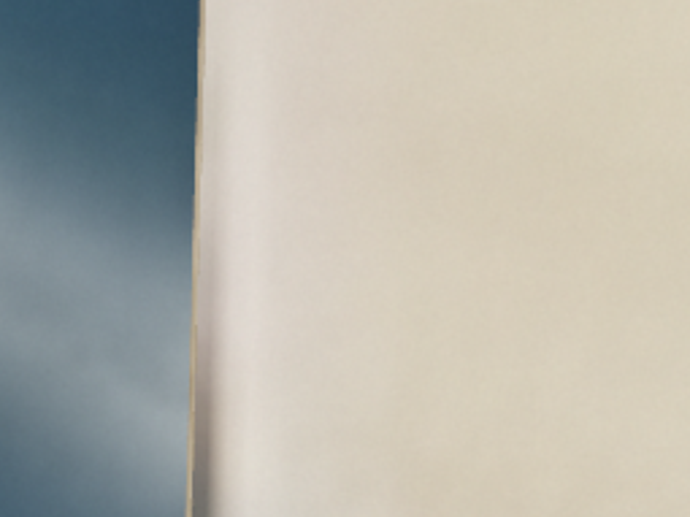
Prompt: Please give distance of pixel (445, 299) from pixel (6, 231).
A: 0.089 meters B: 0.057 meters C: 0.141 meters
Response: C: 0.141 meters

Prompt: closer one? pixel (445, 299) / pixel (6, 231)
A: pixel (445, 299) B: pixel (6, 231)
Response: A: pixel (445, 299)

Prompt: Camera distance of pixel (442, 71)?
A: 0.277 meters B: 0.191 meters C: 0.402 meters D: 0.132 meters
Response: D: 0.132 meters

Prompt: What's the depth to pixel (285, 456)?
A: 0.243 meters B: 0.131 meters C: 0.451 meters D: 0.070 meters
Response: B: 0.131 meters

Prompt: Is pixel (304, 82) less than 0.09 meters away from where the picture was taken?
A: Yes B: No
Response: B: No

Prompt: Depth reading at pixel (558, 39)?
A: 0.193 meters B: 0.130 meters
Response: B: 0.130 meters

